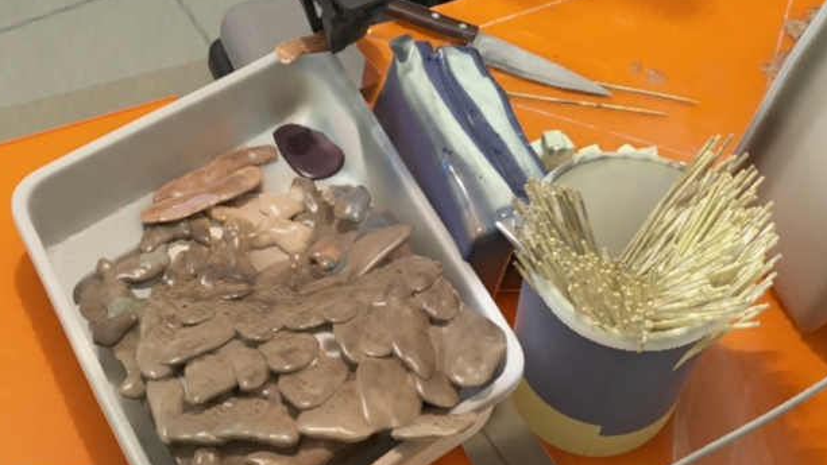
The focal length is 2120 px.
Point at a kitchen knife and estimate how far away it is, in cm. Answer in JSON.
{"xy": [476, 38], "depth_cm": 219.0}
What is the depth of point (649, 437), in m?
1.891
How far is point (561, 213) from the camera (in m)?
1.841
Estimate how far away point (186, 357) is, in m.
1.832
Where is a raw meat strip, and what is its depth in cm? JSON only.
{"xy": [263, 152], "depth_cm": 207.4}
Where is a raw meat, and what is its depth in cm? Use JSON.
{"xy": [246, 361], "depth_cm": 182.3}
